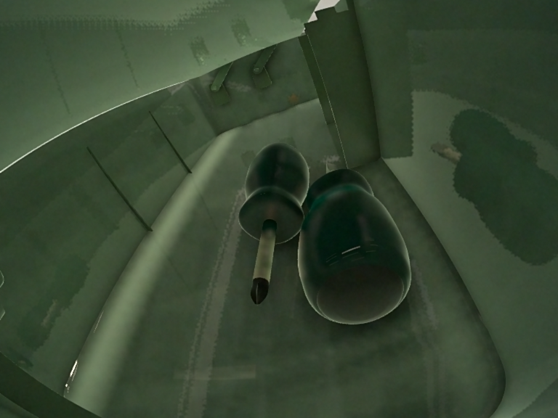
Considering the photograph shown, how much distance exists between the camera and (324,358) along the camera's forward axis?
0.230 ft

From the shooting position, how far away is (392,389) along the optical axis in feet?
0.177

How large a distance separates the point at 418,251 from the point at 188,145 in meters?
0.284

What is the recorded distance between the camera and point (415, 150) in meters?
0.094

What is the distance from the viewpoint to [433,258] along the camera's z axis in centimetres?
8.3

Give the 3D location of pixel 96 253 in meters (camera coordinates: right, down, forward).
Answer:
(-0.118, 0.029, 0.140)

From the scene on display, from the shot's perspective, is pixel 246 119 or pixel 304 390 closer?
pixel 304 390

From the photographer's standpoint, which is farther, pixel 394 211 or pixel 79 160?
pixel 79 160

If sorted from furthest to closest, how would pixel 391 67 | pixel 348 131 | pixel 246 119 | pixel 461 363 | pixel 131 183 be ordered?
pixel 246 119, pixel 131 183, pixel 348 131, pixel 391 67, pixel 461 363

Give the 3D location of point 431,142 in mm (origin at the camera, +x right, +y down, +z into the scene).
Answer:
(52, -22, 77)

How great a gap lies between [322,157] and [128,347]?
0.559 feet

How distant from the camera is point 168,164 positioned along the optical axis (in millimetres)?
251

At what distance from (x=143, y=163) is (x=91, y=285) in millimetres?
124

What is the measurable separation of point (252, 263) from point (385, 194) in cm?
7.3

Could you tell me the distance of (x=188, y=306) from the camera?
0.361ft

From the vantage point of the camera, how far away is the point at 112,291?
0.140 m

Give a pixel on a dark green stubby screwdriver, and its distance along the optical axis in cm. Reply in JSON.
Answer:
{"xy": [342, 215], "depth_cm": 6.9}

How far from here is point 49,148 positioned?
123 millimetres
